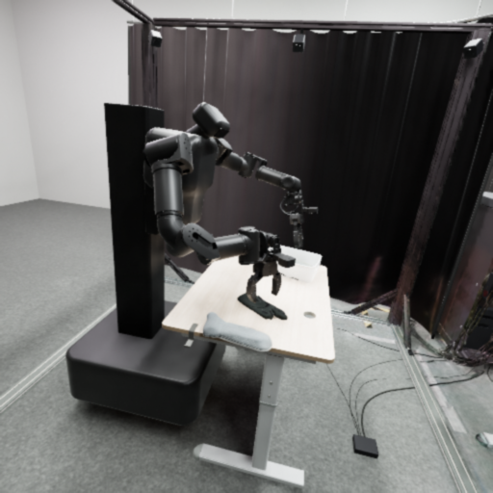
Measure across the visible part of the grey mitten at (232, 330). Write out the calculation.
Actual size ≈ 23.0 cm
Edge pixels: (205, 323), (272, 341)
Apparent size = sqrt((272 - 205)^2 + (341 - 323)^2) = 69 px
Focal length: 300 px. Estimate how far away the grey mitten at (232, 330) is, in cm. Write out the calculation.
Distance from the camera = focal length * actual size / apparent size = 300 * 23.0 / 69 = 100.0 cm
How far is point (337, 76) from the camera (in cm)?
229.1
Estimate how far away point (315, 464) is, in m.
1.279
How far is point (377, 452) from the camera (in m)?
1.326
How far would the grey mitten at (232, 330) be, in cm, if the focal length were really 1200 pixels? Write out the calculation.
Distance from the camera = focal length * actual size / apparent size = 1200 * 23.0 / 69 = 400.0 cm
